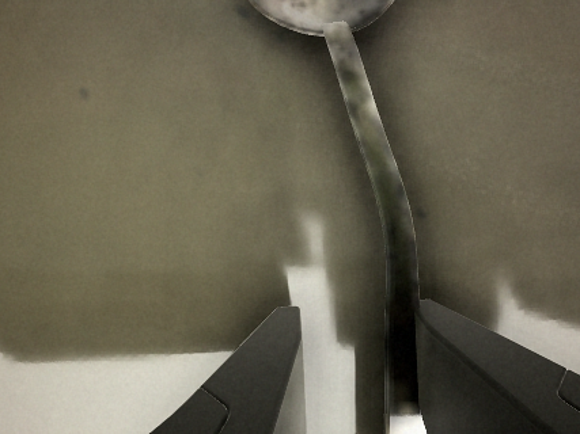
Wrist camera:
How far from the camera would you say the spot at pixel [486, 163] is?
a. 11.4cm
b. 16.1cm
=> a
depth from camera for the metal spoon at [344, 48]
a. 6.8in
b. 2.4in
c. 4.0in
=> c
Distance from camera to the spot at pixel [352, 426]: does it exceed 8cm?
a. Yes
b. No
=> a
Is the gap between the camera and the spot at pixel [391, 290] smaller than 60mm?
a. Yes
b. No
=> b
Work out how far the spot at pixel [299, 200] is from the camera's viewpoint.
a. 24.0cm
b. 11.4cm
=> b
